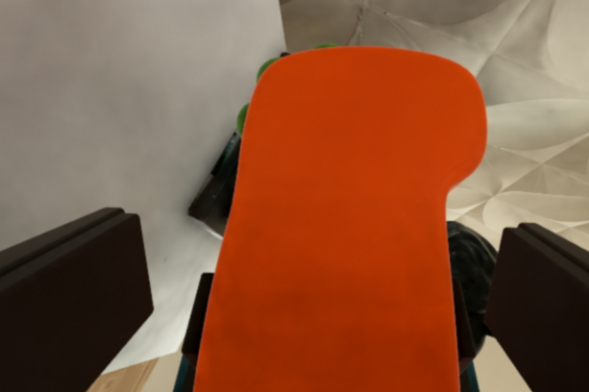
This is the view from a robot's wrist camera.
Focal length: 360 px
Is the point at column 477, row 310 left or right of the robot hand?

Right

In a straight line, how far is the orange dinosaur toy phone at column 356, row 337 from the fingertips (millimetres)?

Approximately 24 mm

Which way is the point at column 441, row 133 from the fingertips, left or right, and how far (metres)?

0.032 m to the right

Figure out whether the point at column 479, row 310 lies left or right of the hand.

Right

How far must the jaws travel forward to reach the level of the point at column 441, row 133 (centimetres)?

Approximately 3.4 cm

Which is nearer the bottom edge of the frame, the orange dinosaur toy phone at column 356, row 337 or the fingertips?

The orange dinosaur toy phone at column 356, row 337

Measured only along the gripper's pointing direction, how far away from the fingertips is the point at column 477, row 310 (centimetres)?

Approximately 21.1 cm

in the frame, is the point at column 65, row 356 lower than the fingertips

Yes

